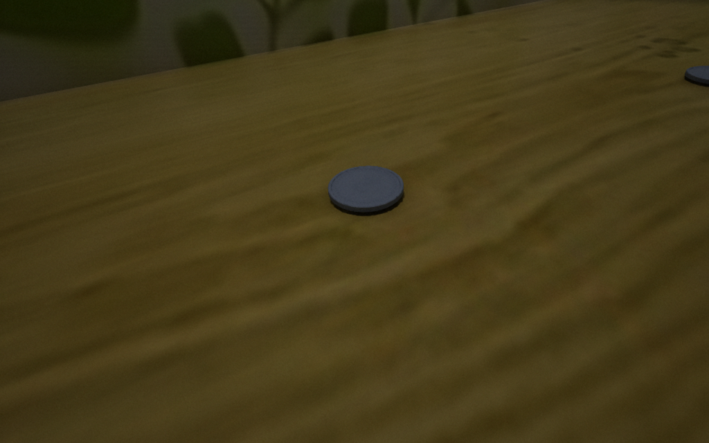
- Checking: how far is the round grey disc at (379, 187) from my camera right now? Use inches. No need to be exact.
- about 4 in
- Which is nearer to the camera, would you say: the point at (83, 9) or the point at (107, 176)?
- the point at (107, 176)
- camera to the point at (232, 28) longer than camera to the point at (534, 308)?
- yes
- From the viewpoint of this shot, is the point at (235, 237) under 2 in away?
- no
